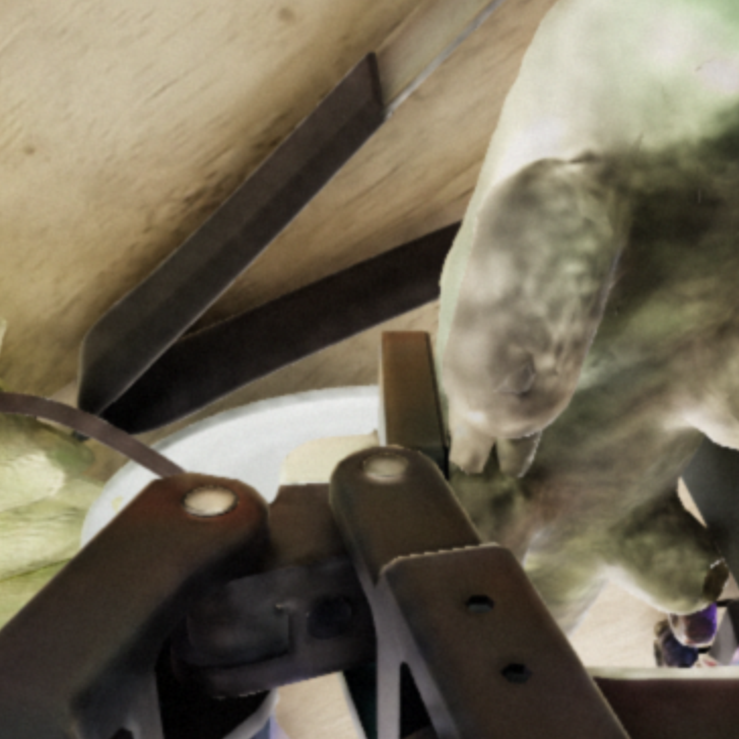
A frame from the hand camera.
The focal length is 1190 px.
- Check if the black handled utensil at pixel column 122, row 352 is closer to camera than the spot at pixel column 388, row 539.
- no
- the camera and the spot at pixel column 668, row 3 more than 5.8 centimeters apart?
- yes
